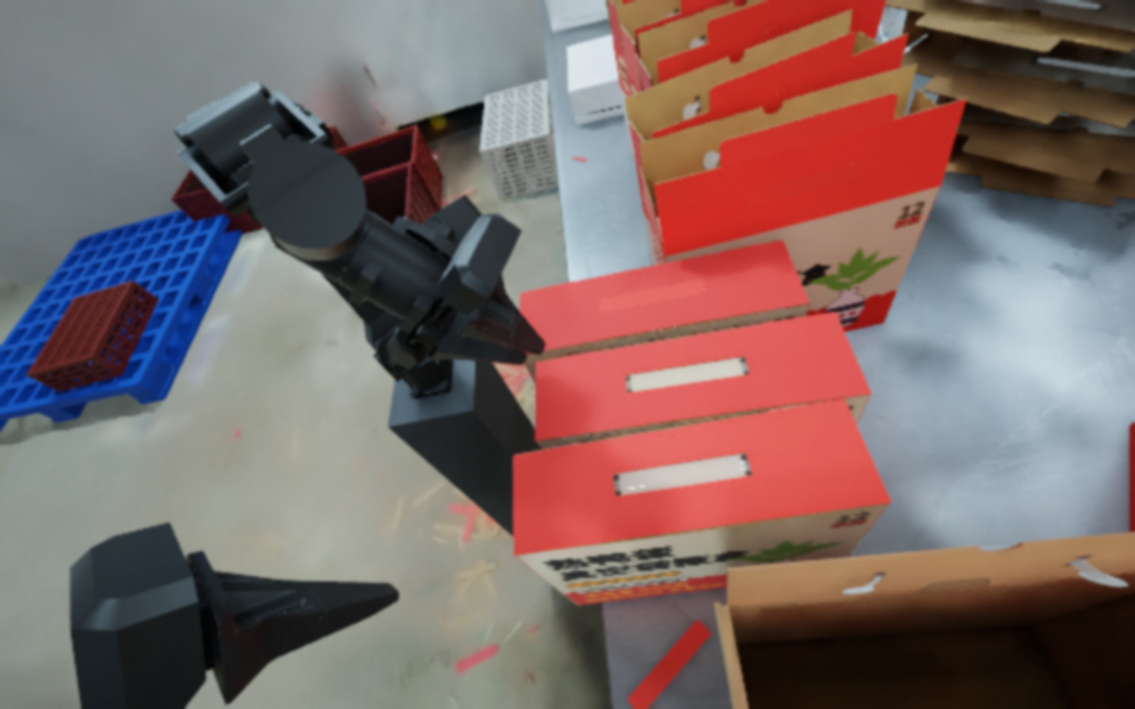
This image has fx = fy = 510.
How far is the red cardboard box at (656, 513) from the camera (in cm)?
38.0
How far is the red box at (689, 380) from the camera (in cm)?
43.6
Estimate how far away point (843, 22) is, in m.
0.590
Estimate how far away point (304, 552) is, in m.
1.572
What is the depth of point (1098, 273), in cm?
65.4
